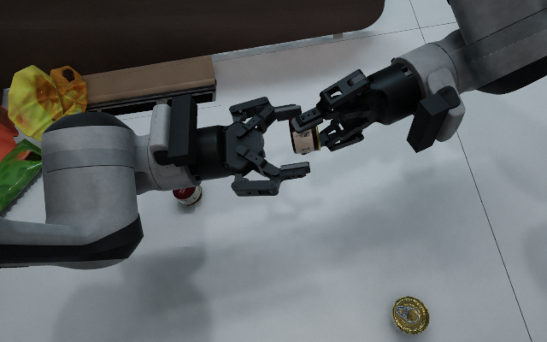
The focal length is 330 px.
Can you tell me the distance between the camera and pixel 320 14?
76.6cm

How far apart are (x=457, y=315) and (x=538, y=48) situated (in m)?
0.398

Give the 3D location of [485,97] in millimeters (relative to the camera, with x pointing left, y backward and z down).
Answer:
(-437, -688, -150)

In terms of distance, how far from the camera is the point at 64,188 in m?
0.354

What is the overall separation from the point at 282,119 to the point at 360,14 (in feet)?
1.435

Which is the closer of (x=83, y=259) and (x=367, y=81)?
(x=83, y=259)

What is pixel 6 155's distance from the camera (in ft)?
2.597

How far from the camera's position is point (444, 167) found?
25.10 inches

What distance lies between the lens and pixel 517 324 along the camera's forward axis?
1.666 feet

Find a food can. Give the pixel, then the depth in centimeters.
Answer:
(414, 321), 50.0 centimeters

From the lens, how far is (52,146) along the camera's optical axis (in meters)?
0.361

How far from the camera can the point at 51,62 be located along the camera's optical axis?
0.863 meters

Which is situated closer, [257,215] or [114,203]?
[114,203]

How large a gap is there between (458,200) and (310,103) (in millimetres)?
358

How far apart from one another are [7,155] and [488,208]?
103.3 centimetres

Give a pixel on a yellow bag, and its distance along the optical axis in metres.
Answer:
(56, 95), 0.815 metres

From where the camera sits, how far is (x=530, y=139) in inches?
24.91

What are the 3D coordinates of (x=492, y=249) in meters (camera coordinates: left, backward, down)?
(-0.367, -0.560, 0.131)

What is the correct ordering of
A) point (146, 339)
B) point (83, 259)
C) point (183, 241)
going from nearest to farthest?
point (83, 259)
point (146, 339)
point (183, 241)
